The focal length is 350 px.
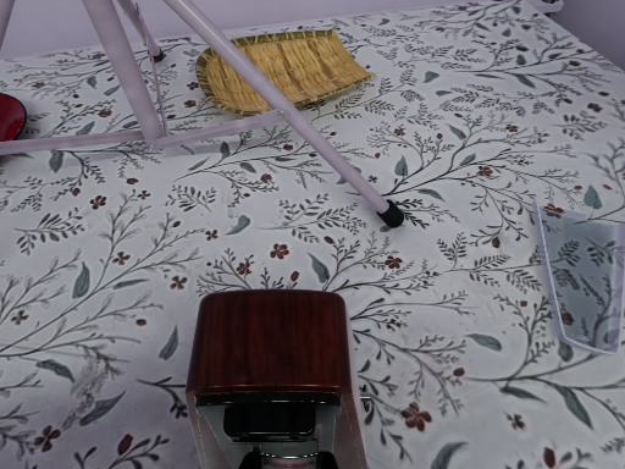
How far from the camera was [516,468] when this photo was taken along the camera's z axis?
0.795 feet

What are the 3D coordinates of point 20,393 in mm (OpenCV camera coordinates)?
(-213, 115, 256)

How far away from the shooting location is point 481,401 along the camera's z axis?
0.864 ft

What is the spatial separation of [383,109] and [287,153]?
0.145m

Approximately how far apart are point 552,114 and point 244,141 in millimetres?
385

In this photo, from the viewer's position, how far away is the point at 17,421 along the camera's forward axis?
0.247 metres

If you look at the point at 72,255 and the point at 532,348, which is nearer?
the point at 532,348

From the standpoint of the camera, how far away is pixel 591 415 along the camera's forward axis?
261 millimetres

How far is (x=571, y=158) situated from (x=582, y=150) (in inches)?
0.85

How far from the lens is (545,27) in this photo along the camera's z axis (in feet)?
1.868

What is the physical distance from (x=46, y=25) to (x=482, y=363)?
696 mm

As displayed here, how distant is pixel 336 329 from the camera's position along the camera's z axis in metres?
0.088

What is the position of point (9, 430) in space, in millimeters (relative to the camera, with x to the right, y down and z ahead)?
(-210, 134, 244)

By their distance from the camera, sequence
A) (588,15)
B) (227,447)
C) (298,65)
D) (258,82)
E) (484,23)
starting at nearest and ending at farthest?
1. (227,447)
2. (258,82)
3. (298,65)
4. (484,23)
5. (588,15)

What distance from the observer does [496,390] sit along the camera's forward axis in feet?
0.879

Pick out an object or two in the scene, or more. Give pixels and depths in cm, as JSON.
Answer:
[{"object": "transparent tapered tray", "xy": [592, 305], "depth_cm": 30.1}]

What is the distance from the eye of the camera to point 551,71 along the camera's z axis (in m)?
0.499

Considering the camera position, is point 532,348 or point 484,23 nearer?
point 532,348
